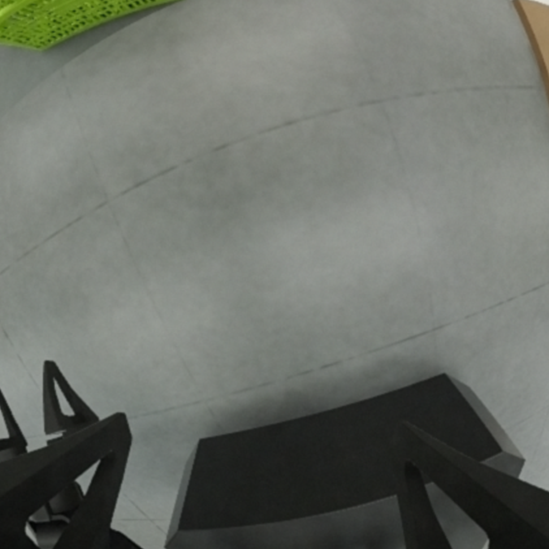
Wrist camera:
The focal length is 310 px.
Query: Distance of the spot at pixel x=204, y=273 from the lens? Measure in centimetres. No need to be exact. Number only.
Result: 48
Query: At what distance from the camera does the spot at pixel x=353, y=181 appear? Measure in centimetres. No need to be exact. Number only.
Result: 45
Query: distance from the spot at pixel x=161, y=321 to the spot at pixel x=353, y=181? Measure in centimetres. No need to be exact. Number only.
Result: 38
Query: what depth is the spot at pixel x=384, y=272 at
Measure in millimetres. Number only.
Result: 486
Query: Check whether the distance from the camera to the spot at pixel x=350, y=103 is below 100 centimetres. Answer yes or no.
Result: yes
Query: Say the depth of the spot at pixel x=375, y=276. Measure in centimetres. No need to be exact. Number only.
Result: 49
